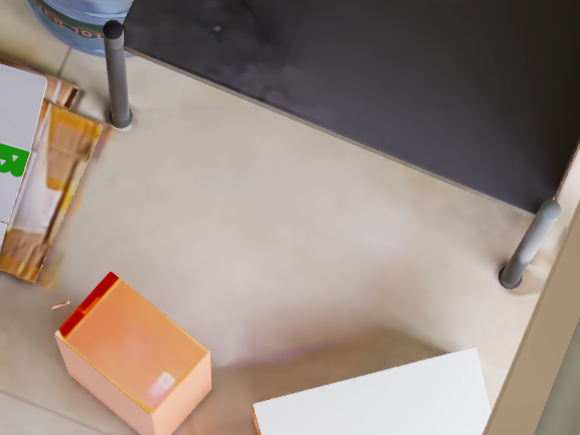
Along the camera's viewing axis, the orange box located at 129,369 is 3.87 m out.
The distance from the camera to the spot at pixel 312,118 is 3.81 m.
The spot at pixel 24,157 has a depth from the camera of 4.18 m.
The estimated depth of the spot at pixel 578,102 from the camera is 3.82 m.
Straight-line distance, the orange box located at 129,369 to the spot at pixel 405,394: 0.40 m.
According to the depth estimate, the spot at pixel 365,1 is 3.85 m from the camera.
